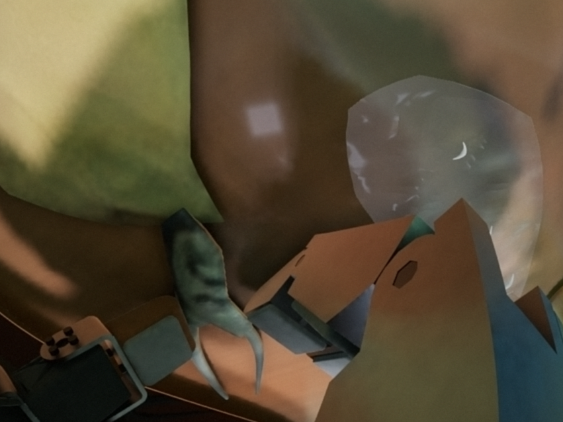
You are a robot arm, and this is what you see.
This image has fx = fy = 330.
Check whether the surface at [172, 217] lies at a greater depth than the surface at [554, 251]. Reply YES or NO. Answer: NO
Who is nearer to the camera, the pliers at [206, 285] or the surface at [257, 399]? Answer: the pliers at [206, 285]
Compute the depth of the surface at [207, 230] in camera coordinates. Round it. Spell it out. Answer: twelve centimetres
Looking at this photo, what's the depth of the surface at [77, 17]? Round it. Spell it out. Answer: six centimetres
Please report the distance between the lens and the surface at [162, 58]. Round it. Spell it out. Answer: seven centimetres
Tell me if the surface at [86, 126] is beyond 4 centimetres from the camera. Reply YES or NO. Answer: YES
